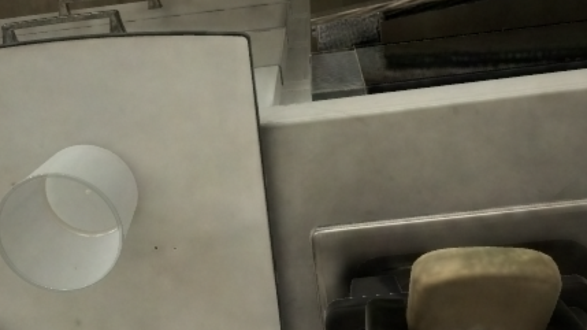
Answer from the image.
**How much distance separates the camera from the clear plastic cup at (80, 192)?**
Approximately 496 mm.

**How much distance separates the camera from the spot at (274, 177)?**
Approximately 503 mm.

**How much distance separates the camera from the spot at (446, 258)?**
Approximately 141 mm.

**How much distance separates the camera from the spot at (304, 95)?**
Approximately 693 mm.

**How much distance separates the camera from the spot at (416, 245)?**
Approximately 510 mm.

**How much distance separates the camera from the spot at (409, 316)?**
Approximately 151 mm.

